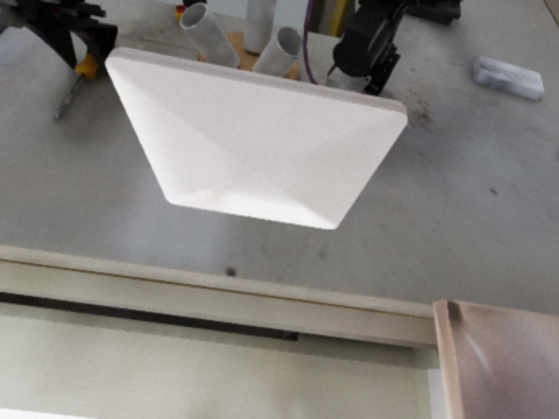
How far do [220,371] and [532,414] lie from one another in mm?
978

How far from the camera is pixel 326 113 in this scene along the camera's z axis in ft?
0.283

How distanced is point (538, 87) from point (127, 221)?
2.780 feet

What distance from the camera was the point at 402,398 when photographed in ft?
3.394

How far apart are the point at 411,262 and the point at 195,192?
37.4 cm

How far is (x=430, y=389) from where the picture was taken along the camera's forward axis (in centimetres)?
105.0

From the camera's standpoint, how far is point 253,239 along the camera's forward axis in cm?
41.1

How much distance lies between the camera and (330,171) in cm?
11.0

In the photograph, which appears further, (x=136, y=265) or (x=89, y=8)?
(x=89, y=8)

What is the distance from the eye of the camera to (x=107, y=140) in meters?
0.463

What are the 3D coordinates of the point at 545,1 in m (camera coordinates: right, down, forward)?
(0.818, -0.639, 0.871)

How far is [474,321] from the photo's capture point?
25.2cm

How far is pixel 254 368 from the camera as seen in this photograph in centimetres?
103.6

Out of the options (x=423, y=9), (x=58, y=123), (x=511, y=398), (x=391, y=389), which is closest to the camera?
(x=511, y=398)

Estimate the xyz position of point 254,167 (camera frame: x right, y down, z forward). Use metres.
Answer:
(-0.010, -0.017, 0.114)

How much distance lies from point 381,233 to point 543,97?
1.872 feet

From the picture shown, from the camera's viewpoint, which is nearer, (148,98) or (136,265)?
(148,98)

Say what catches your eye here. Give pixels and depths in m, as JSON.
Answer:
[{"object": "white rectangular block", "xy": [509, 76], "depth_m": 0.626}]
